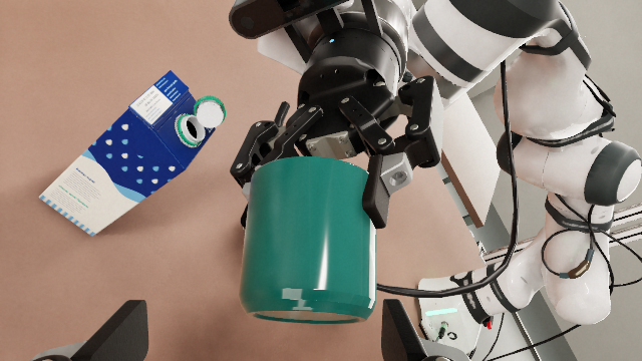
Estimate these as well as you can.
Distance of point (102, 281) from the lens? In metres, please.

0.456 m

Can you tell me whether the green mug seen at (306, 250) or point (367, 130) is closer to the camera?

The green mug seen at (306, 250)

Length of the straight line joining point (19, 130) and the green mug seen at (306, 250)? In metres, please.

0.441 m

